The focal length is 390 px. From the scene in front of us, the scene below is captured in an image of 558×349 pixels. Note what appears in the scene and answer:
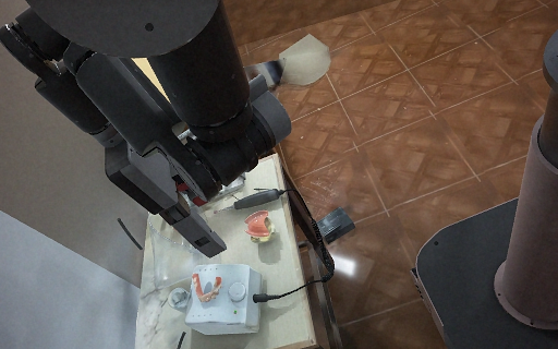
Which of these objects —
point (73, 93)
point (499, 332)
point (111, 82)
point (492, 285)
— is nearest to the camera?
point (111, 82)

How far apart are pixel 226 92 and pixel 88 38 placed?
0.178 meters

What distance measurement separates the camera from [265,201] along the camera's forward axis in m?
0.901

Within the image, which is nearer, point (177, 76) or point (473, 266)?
point (177, 76)

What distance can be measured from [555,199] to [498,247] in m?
0.568

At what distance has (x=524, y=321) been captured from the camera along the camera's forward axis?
0.939 meters

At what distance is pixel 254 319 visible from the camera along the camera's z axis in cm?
74.2

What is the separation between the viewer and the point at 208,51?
1.091 ft

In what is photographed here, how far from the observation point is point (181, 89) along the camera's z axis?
356 millimetres

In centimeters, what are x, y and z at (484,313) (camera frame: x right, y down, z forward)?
(51.5, 34.8, 98.9)

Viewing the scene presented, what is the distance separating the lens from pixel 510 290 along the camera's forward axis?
3.008ft

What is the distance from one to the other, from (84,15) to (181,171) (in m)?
0.268

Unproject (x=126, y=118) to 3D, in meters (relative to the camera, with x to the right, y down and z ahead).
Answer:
(-0.163, -0.060, 0.423)

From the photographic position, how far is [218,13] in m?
0.325

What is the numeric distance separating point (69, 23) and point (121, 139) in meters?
0.374

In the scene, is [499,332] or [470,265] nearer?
[499,332]

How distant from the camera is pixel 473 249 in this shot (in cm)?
108.6
